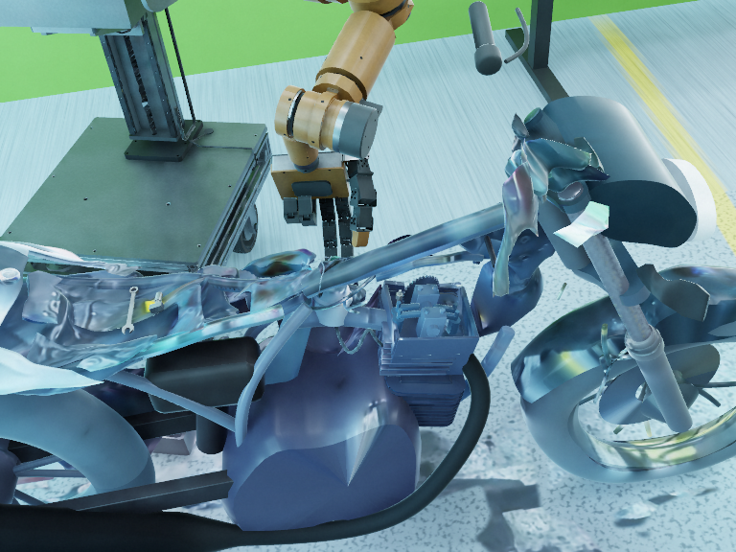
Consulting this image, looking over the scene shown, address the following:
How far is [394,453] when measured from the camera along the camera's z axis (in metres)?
1.451

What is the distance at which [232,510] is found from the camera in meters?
1.498

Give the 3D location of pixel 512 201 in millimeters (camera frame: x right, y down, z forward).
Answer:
(177, -91, 992)

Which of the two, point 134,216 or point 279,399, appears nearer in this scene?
point 279,399

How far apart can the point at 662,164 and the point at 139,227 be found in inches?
50.45

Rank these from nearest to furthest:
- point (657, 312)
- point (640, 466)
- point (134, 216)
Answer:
1. point (657, 312)
2. point (640, 466)
3. point (134, 216)

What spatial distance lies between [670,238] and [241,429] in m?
0.786

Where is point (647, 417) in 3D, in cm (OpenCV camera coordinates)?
(59.5, 30.1, 172.4)

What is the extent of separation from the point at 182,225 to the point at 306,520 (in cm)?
81.8

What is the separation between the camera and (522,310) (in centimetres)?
148.4

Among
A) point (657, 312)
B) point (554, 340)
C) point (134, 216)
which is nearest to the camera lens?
point (657, 312)

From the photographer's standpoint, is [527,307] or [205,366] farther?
[527,307]

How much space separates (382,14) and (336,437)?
0.714 meters

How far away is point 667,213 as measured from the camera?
46.07 inches

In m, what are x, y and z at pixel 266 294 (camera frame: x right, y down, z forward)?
(-0.166, 0.031, 1.332)

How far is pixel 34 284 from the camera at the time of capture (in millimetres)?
1321

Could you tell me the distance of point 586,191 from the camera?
1.130 metres

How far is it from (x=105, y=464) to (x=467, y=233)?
0.795m

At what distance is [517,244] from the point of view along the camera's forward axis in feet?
4.388

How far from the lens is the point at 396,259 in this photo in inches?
51.33

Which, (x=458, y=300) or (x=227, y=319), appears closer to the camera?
(x=227, y=319)

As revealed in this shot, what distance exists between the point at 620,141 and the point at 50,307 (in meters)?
0.926

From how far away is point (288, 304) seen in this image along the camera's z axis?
1.381m
